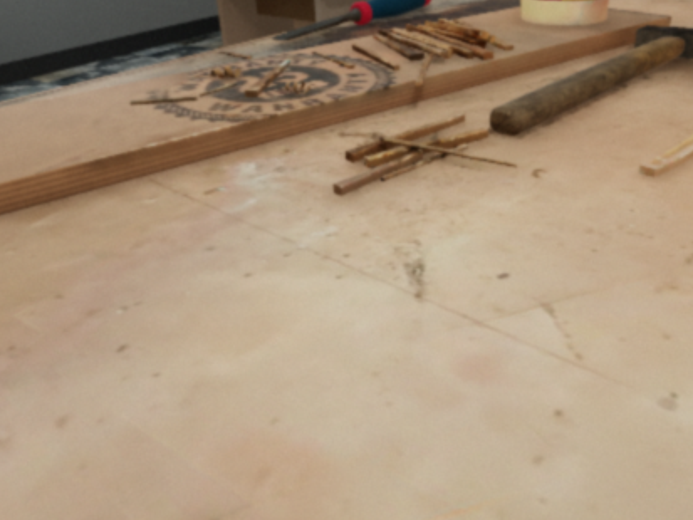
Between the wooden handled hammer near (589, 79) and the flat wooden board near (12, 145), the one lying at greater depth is the wooden handled hammer.
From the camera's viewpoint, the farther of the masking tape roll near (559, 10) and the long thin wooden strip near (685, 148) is the masking tape roll.
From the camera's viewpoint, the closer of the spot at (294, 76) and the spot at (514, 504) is the spot at (514, 504).
